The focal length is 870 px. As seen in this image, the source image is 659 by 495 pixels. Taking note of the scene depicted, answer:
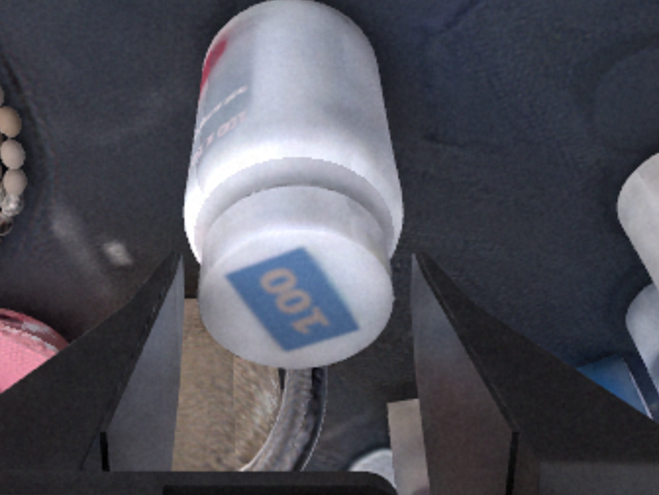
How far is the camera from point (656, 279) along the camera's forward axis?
0.262 m

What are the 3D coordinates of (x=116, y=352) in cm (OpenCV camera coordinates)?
(-3.4, 1.7, 13.8)

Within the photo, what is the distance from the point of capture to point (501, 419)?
4.96 inches

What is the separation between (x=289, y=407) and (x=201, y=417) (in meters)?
0.039

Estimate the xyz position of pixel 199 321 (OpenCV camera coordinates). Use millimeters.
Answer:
(-43, 25, 289)

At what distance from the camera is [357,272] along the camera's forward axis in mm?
175

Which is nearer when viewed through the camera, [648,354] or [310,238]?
[310,238]

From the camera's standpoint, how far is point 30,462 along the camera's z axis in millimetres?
110

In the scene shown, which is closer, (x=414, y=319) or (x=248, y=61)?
(x=414, y=319)

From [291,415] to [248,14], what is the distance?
105mm

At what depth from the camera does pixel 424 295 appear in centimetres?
17.2

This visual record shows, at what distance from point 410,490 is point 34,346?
140mm

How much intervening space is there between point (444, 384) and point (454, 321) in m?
0.012

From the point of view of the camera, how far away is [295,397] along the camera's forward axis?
22.6 cm

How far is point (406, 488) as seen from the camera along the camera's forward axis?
31.4 centimetres

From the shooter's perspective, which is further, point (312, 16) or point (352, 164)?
point (312, 16)

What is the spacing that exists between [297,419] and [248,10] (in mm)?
108

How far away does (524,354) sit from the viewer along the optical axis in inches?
5.58

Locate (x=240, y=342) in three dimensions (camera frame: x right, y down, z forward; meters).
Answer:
(-0.019, 0.020, 0.187)

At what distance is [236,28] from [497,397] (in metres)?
0.136

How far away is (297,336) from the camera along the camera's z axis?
7.33 inches

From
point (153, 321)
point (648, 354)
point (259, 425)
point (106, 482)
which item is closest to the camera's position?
point (106, 482)

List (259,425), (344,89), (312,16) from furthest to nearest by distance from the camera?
(259,425), (312,16), (344,89)
